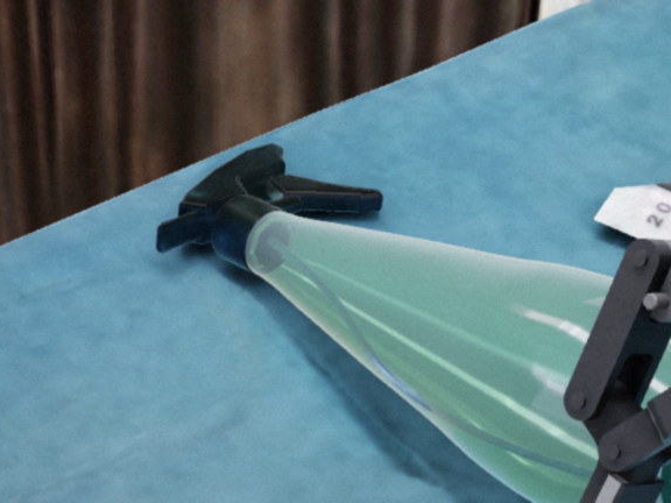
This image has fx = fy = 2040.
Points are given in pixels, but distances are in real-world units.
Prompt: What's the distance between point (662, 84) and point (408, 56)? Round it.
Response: 19 cm

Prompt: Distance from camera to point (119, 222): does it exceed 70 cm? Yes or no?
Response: yes

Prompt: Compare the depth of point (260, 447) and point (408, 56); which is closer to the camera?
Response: point (260, 447)

